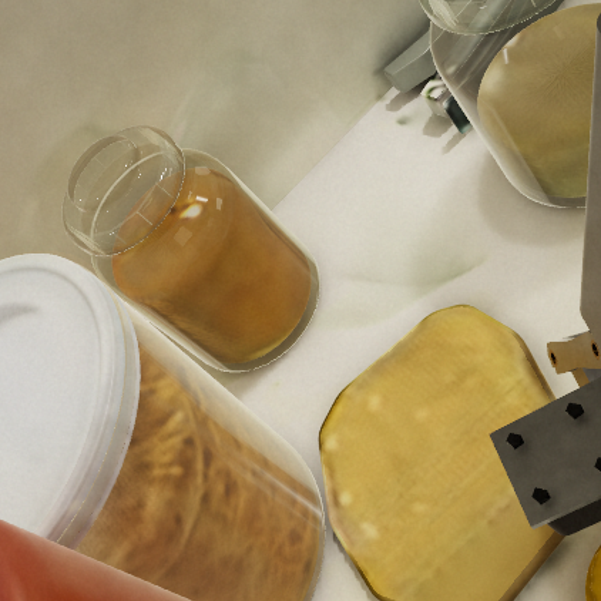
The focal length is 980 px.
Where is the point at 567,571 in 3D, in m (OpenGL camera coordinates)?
(0.096, -0.100, -0.371)

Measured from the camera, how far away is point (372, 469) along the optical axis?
0.424m

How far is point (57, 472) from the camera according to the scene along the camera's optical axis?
304 millimetres

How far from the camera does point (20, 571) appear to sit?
0.617 feet

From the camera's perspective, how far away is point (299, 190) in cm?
53.9

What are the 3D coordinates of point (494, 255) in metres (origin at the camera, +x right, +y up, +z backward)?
(0.085, 0.020, -0.454)

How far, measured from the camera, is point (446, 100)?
482 millimetres

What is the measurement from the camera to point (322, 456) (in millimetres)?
440

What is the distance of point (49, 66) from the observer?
1.398ft

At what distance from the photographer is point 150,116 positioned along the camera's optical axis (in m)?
0.468

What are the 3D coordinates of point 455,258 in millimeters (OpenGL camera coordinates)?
(69, 19, -465)

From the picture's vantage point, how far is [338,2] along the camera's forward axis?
0.491 metres
